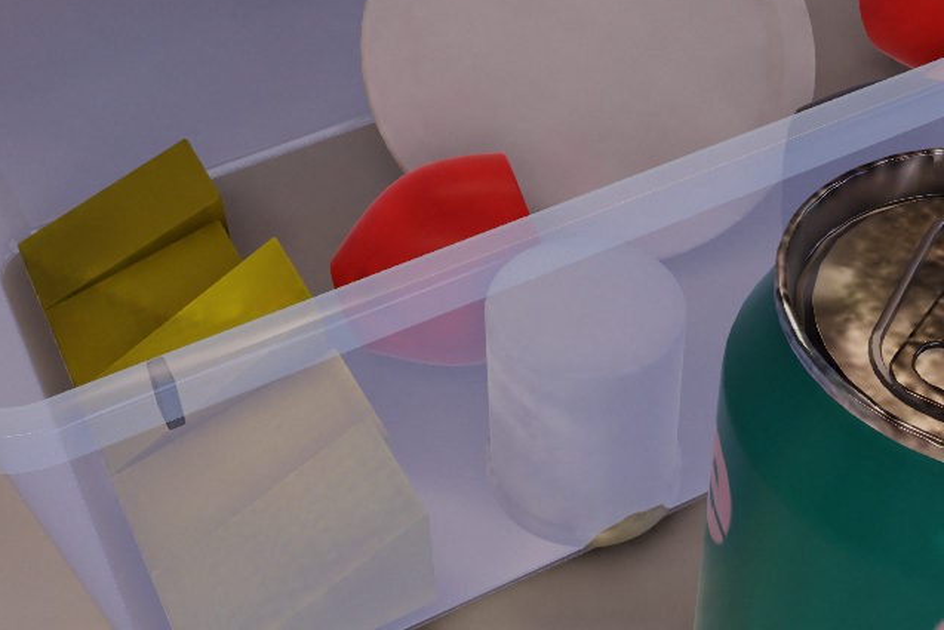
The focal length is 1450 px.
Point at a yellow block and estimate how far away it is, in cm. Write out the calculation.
Location: (97, 227)
Endpoints: (24, 266), (214, 183)
Size in the image = √((214 − 24)² + (266 − 183)²) = 207 px
Actual size ≈ 5.2 cm
Distance = focal length × actual size / size in the image = 1450 × 5.2 / 207 = 36.4 cm
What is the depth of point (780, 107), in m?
0.359
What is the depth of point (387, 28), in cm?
36.4
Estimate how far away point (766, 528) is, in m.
0.180
